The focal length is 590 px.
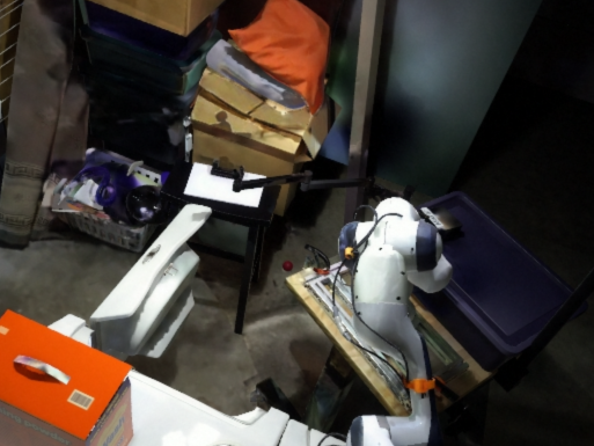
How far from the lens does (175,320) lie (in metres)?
2.044

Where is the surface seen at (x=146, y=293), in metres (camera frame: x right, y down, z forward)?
(-0.451, 0.211, 1.755)

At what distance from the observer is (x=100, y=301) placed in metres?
2.678

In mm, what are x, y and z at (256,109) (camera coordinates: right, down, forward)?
(-167, -467, 2417)

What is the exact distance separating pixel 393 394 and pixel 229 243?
57.76 inches

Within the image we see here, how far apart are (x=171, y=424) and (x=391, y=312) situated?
64.3 cm

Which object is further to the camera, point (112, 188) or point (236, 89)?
point (112, 188)

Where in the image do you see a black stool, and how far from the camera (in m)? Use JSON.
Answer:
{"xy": [171, 188], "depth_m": 2.307}

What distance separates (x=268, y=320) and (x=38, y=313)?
102.2 centimetres

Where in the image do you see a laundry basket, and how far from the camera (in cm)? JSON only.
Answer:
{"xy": [130, 209], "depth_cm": 267.7}

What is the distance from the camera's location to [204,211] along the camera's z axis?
1960 mm

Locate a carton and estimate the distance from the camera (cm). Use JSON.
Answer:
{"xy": [275, 112], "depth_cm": 241.1}

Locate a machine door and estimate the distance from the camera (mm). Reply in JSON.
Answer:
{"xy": [151, 323], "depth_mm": 1785}

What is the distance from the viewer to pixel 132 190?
2727 mm

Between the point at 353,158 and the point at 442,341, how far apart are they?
4.285ft

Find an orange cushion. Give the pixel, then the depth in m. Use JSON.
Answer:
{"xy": [292, 56], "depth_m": 2.425}

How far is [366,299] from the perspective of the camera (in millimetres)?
1111

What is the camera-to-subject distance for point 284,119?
2.391 m

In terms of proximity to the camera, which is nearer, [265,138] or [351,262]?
[351,262]

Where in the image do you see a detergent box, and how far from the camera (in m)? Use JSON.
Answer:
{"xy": [26, 408], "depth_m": 1.082}

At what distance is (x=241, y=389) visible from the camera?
2.504 meters

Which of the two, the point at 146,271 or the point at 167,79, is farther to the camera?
the point at 167,79

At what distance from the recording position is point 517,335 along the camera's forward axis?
172.4cm
